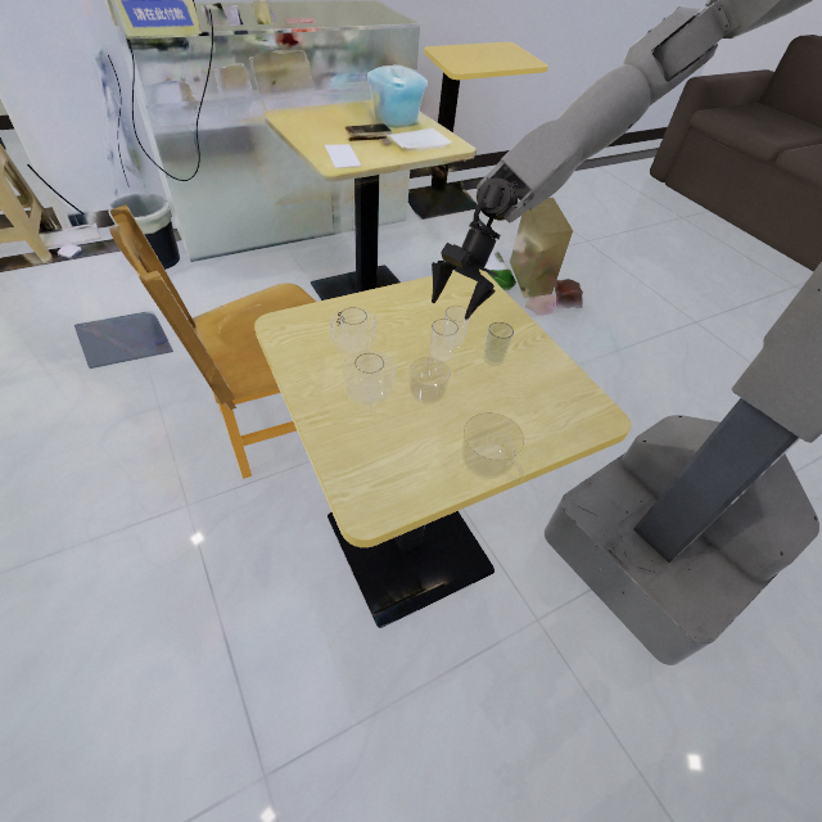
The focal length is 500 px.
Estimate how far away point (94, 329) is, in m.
2.141
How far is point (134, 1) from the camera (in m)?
1.782
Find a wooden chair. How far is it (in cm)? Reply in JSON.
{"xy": [216, 353], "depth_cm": 151.3}
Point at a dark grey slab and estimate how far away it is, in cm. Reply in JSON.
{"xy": [102, 346], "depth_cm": 207.8}
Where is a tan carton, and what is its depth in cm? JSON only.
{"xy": [547, 225], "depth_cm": 232.5}
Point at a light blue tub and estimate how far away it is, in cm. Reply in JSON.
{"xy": [397, 82], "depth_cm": 179.8}
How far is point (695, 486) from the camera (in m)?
1.194
